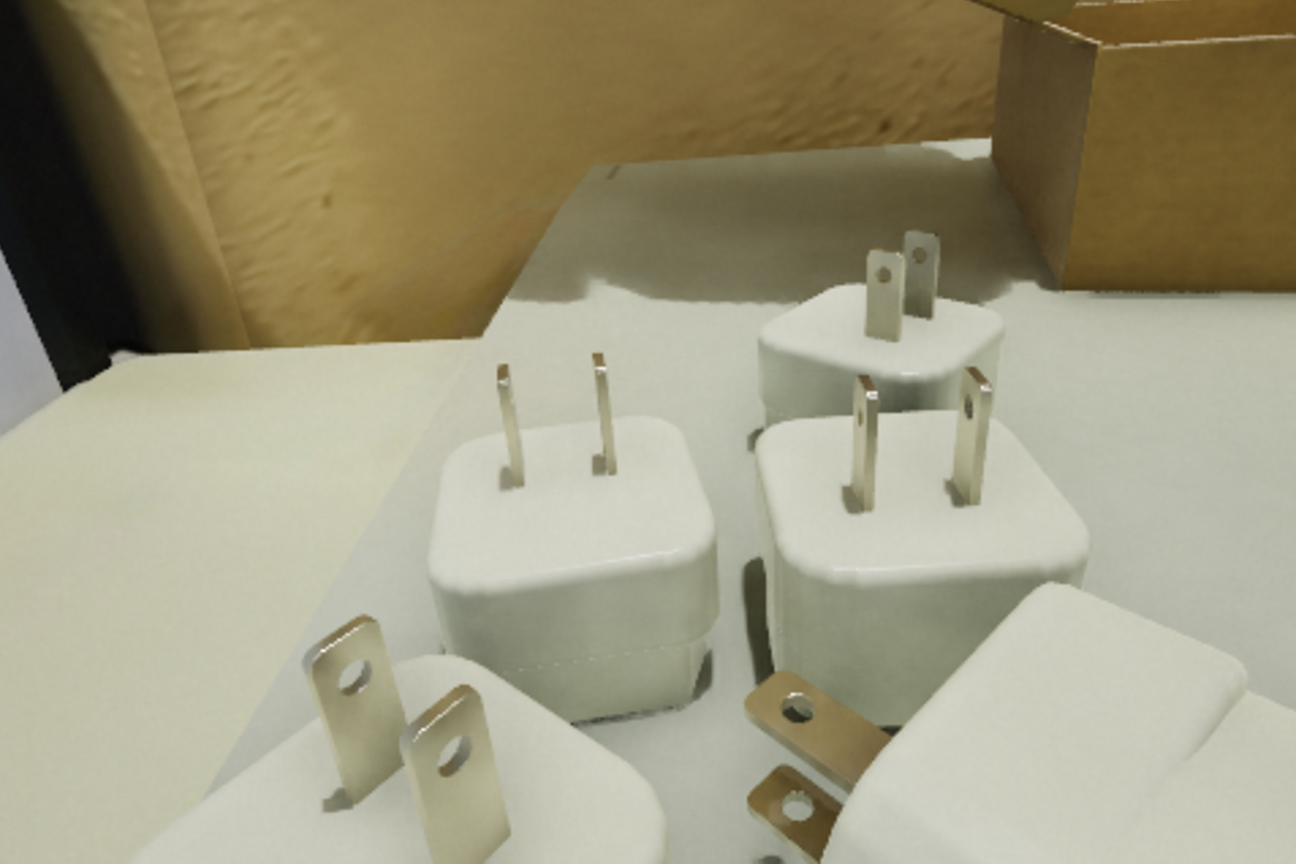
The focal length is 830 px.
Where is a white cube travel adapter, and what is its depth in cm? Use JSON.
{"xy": [604, 588], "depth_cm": 9.6}
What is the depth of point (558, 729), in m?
0.075
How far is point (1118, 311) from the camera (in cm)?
20.7
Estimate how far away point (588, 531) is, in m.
0.101
